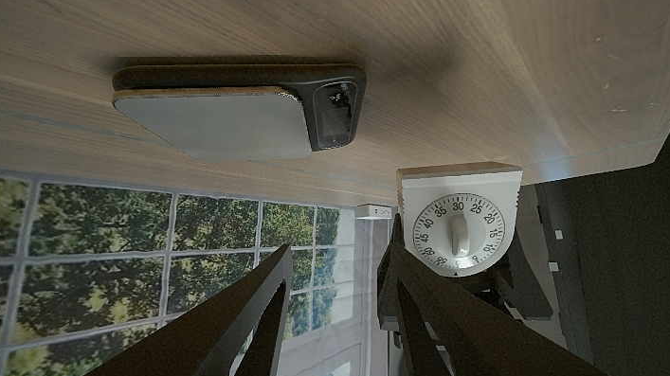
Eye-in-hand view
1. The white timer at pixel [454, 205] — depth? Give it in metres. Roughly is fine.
0.17m
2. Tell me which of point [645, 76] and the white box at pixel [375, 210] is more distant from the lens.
the white box at pixel [375, 210]
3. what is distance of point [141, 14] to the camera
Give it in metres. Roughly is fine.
0.16m
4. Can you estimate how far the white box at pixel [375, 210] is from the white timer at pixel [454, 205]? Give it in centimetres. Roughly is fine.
74cm
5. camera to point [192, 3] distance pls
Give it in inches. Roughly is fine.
6in
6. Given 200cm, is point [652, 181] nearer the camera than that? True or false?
true
